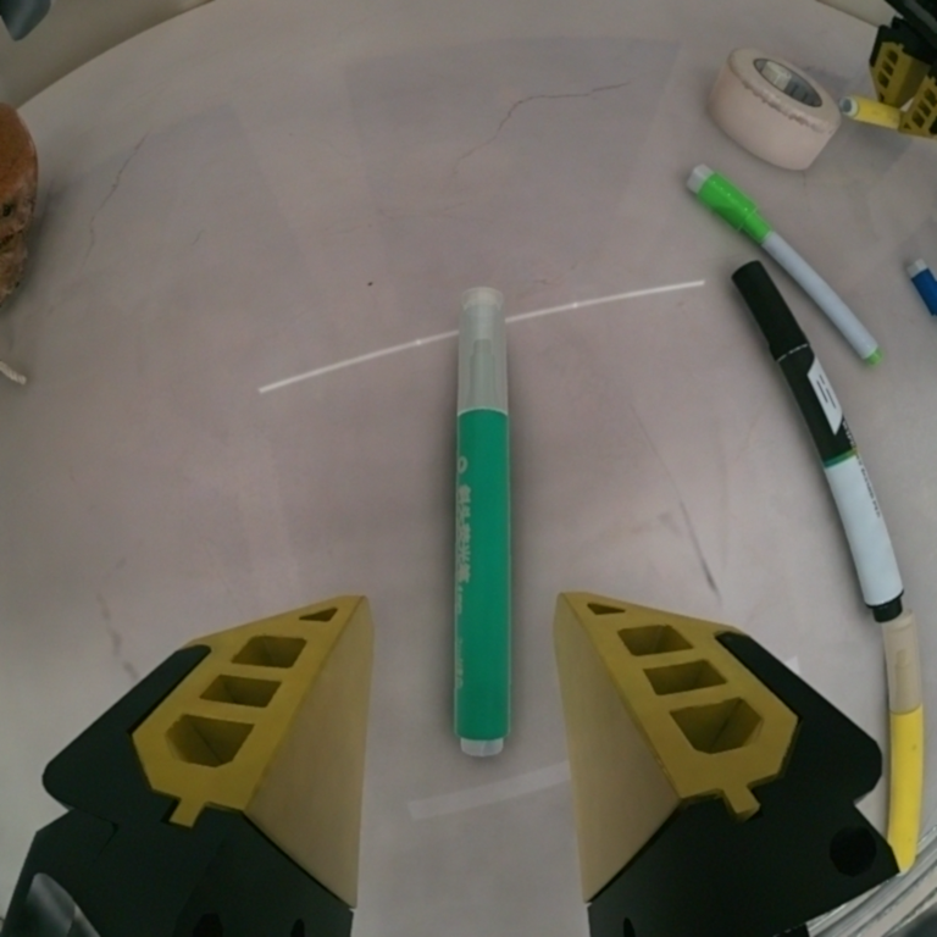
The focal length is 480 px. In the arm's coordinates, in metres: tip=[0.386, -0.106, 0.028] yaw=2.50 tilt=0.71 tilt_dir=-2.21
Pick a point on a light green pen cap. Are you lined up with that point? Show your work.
Light green pen cap: pixel (719, 201)
Spot straight below the gripper: (464, 599)
Offset right in the image: about 0.111 m
Offset up in the image: about 0.153 m
Image right, in the arm's axes = (cos(yaw), sin(yaw)) = (cos(2.50), sin(2.50)) = (-0.801, 0.598)
Image up, in the arm's axes = (-sin(yaw), cos(yaw)) = (-0.598, -0.801)
Move = offset right * image right + offset up * image up = 0.111 * (-0.801, 0.598) + 0.153 * (-0.598, -0.801) = (-0.180, -0.056) m
Target = tip + move = (0.386, -0.106) + (-0.180, -0.056) = (0.206, -0.162) m
Distance to move = sqrt((-0.180)^2 + (-0.056)^2) = 0.189 m
Lined up (within 0.02 m)? 0.189 >= 0.02, so no
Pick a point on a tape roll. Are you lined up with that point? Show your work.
Tape roll: pixel (805, 129)
Spot straight below the gripper: (464, 599)
Offset right in the image: about 0.171 m
Offset up in the image: about 0.202 m
Image right, in the arm's axes = (cos(yaw), sin(yaw)) = (cos(2.50), sin(2.50)) = (-0.801, 0.598)
Image up, in the arm's axes = (-sin(yaw), cos(yaw)) = (-0.598, -0.801)
Move = offset right * image right + offset up * image up = 0.171 * (-0.801, 0.598) + 0.202 * (-0.598, -0.801) = (-0.258, -0.060) m
Target = tip + move = (0.386, -0.106) + (-0.258, -0.060) = (0.128, -0.166) m
Distance to move = sqrt((-0.258)^2 + (-0.060)^2) = 0.265 m
Lined up (within 0.02 m)? 0.265 >= 0.02, so no
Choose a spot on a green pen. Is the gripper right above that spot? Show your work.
Green pen: pixel (484, 450)
Spot straight below the gripper: (464, 599)
Offset right in the image: about 0.007 m
Offset up in the image: about 0.041 m
Image right, in the arm's axes = (cos(yaw), sin(yaw)) = (cos(2.50), sin(2.50)) = (-0.801, 0.598)
Image up, in the arm's axes = (-sin(yaw), cos(yaw)) = (-0.598, -0.801)
Move = offset right * image right + offset up * image up = 0.007 * (-0.801, 0.598) + 0.041 * (-0.598, -0.801) = (-0.030, -0.029) m
Target = tip + move = (0.386, -0.106) + (-0.030, -0.029) = (0.356, -0.135) m
Distance to move = sqrt((-0.030)^2 + (-0.029)^2) = 0.042 m
Lined up (within 0.02 m)? 0.042 >= 0.02, so no
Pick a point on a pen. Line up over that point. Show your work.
Pen: pixel (880, 574)
Spot straight below the gripper: (464, 599)
Offset right in the image: about 0.149 m
Offset up in the image: about -0.004 m
Image right, in the arm's axes = (cos(yaw), sin(yaw)) = (cos(2.50), sin(2.50)) = (-0.801, 0.598)
Image up, in the arm's axes = (-sin(yaw), cos(yaw)) = (-0.598, -0.801)
Move = offset right * image right + offset up * image up = 0.149 * (-0.801, 0.598) + (-0.004) * (-0.598, -0.801) = (-0.117, 0.092) m
Target = tip + move = (0.386, -0.106) + (-0.117, 0.092) = (0.269, -0.014) m
Distance to move = sqrt((-0.117)^2 + 0.092^2) = 0.149 m
Lined up before moving (within 0.02 m)? 0.149 >= 0.02, so no
